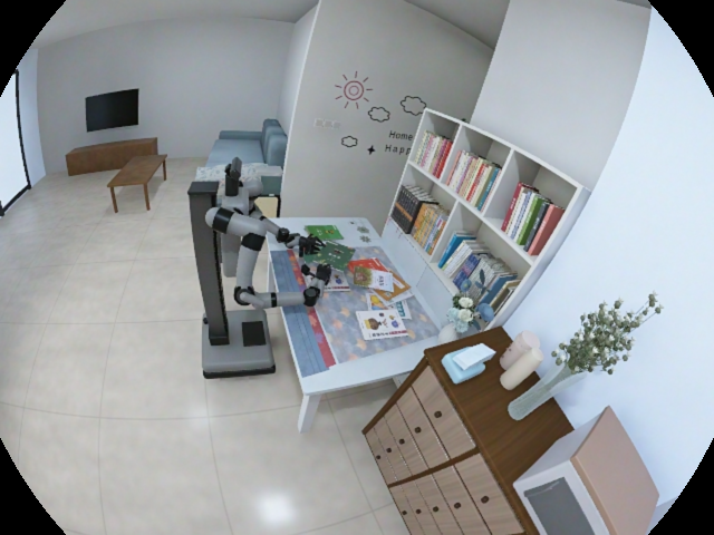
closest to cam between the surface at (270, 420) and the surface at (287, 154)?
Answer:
surface at (270, 420)
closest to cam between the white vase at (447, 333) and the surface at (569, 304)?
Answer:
surface at (569, 304)
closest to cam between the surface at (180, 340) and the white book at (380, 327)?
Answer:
white book at (380, 327)
